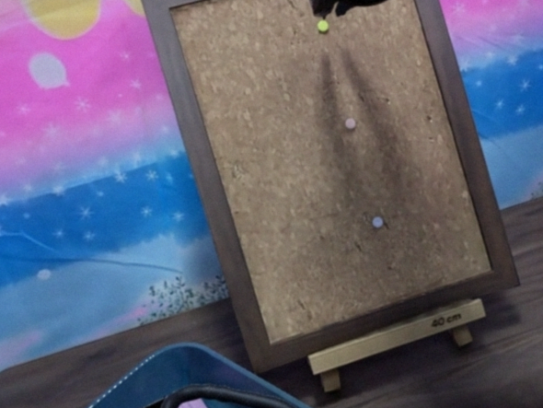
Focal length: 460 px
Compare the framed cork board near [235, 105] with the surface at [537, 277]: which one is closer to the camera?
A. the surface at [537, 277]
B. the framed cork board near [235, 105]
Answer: B
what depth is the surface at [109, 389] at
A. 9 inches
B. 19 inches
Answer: B
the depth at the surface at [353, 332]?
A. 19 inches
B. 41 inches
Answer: A
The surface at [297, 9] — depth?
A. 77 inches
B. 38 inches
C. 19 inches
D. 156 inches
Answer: C
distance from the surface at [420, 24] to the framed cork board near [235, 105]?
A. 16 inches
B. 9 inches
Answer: B
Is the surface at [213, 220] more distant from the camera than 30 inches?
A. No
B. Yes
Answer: A
